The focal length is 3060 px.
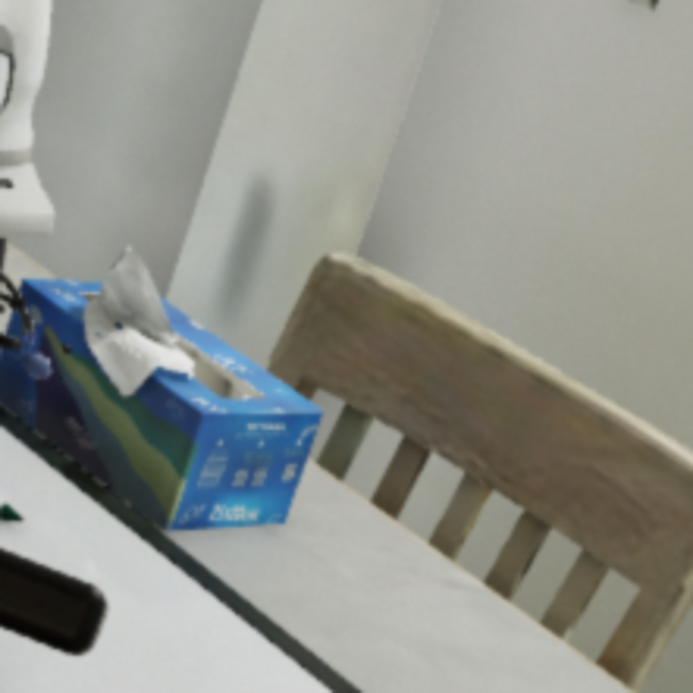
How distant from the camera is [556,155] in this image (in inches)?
149.70

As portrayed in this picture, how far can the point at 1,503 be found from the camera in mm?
2031

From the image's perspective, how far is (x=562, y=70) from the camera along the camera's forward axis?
3794mm

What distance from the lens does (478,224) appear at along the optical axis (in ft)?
12.77

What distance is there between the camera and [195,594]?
203.0cm

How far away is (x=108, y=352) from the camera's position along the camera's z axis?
86.37 inches
